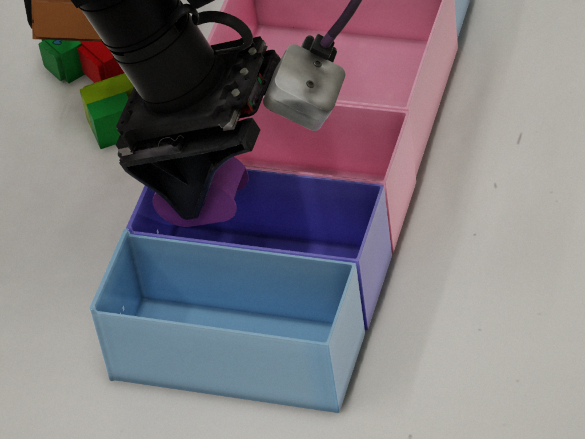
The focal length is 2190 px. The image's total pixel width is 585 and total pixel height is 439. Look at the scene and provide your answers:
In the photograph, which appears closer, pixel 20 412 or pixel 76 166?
pixel 20 412

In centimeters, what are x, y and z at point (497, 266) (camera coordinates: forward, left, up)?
(155.8, -14.6, -3.3)

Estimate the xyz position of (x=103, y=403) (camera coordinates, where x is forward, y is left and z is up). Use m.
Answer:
(1.510, 0.131, -0.127)

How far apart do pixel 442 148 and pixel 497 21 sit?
0.15 m

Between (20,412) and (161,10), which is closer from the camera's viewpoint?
(161,10)

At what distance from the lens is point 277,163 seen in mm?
1647

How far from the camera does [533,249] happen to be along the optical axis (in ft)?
5.13

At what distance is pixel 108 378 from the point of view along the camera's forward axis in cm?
152.5

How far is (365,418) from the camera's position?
147.5 cm

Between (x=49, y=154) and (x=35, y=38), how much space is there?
0.365ft

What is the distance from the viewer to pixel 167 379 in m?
1.51

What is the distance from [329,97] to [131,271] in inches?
8.86

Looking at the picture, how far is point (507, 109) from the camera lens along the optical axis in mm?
1667

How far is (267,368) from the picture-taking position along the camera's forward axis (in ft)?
4.81

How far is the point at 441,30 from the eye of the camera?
5.431 ft

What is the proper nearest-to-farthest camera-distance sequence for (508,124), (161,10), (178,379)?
1. (161,10)
2. (178,379)
3. (508,124)

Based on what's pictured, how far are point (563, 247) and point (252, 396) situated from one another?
253 millimetres
